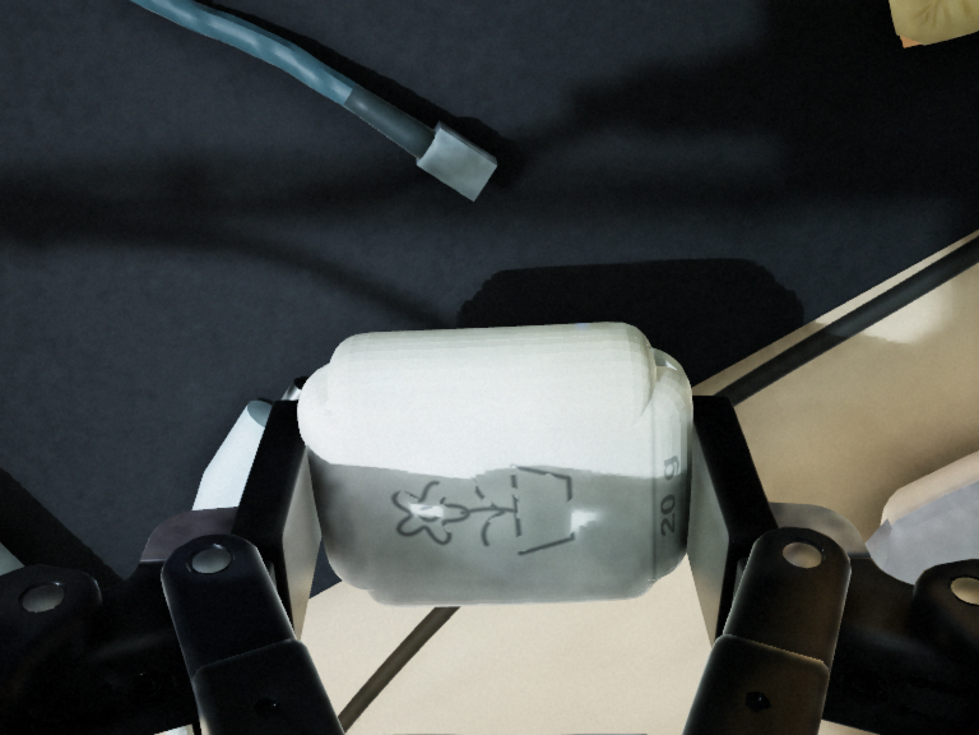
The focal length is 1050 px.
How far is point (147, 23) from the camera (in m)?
0.170
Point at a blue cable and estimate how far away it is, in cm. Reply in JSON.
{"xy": [411, 134], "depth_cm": 16.9}
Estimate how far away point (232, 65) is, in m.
0.174
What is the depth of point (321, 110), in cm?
17.8
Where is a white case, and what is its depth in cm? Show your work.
Position in the image: (560, 439)
Edges: (311, 474), (691, 457)
Apparent size = √((691 − 311)² + (474 − 457)²) = 380 px
Real size ≈ 5.6 cm
Distance from the camera = focal length × real size ÷ apparent size = 1050 × 5.6 ÷ 380 = 15.5 cm
